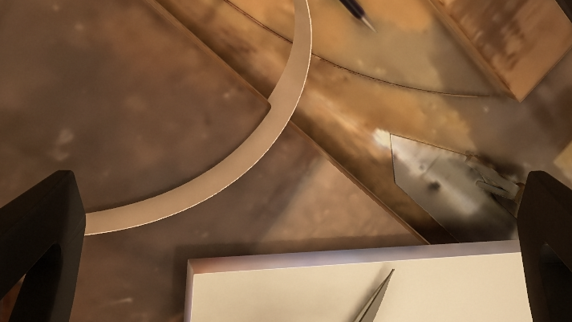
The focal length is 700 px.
With respect to the gripper, is the long wood block at pixel x=500, y=6 located on the left or on the right?
right
Sideways adjustment for the surface at x=267, y=136 (cm)? Roughly is fine. Say it as you would aloud.
two centimetres to the left
